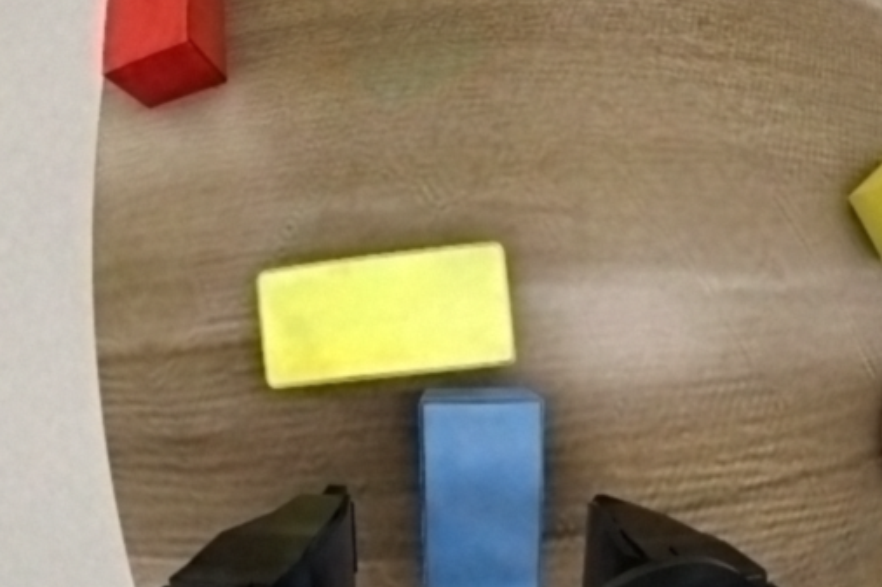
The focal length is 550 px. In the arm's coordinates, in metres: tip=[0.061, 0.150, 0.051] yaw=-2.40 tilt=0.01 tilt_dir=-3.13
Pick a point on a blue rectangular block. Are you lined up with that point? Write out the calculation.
Blue rectangular block: at (502, 460)
Spot straight below the gripper: (468, 522)
Gap right in the image ≈ 0.008 m
Gap up in the image ≈ 0.015 m
Image right, in the arm's axes = (cos(yaw), sin(yaw)) = (cos(-2.40), sin(-2.40)) = (-0.737, -0.675)
Image up, in the arm's axes = (-sin(yaw), cos(yaw)) = (0.675, -0.737)
Move = gap right · image right + gap up · image up = 0.008 · (-0.737, -0.675) + 0.015 · (0.675, -0.737) = (0.004, -0.016) m
Target = tip + move = (0.061, 0.150) + (0.004, -0.016) = (0.065, 0.134) m
Length of the move = √(0.004² + (-0.016)²) = 0.016 m
Lined up (within 0.02 m)? 0.016 < 0.02, so yes
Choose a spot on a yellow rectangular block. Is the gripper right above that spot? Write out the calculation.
Yellow rectangular block: at (417, 293)
Spot straight below the gripper: (468, 522)
Gap right in the image ≈ -0.012 m
Gap up in the image ≈ 0.055 m
Image right, in the arm's axes = (cos(yaw), sin(yaw)) = (cos(-2.40), sin(-2.40)) = (-0.737, -0.675)
Image up, in the arm's axes = (-sin(yaw), cos(yaw)) = (0.675, -0.737)
Move = gap right · image right + gap up · image up = -0.012 · (-0.737, -0.675) + 0.055 · (0.675, -0.737) = (0.046, -0.032) m
Target = tip + move = (0.061, 0.150) + (0.046, -0.032) = (0.107, 0.118) m
Length of the move = √(0.046² + (-0.032)²) = 0.056 m
Lined up (within 0.02 m)? 0.056 ≥ 0.02, so no
